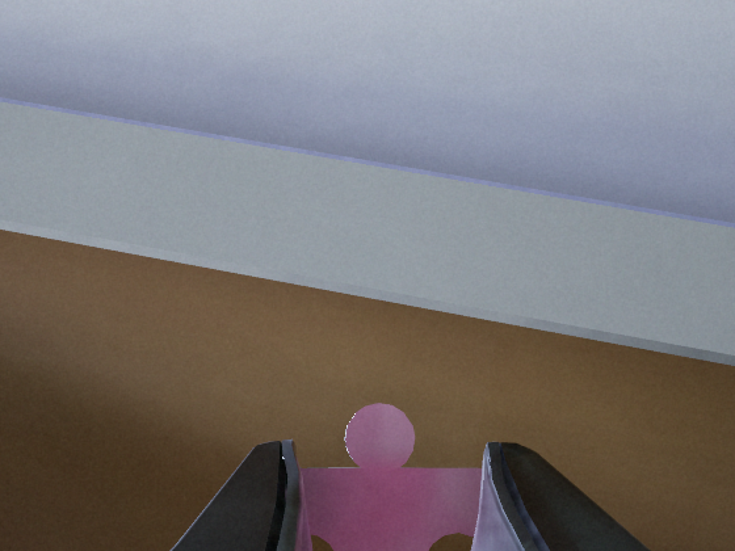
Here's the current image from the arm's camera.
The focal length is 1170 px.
[INFO] foreground pick, the surface at <473, 459> vs the surface at <410, 474>: the surface at <410, 474>
[INFO] range offset the surface at <206, 491> behind the surface at <378, 353>: 4 centimetres
[INFO] depth reading for the surface at <38, 375>: 14 centimetres
